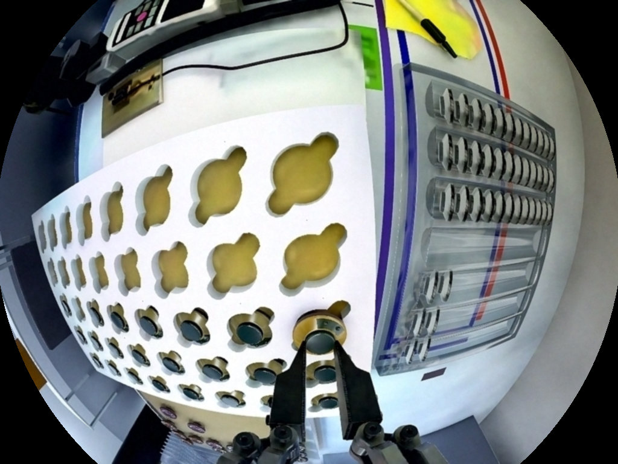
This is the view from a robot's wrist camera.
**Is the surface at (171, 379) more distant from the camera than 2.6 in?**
yes

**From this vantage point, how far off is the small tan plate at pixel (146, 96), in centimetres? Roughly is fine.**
15

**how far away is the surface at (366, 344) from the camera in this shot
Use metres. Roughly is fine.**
0.13

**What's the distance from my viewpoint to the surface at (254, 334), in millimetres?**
126

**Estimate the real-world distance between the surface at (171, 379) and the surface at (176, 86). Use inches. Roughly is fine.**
11

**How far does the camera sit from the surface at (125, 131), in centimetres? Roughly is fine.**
16

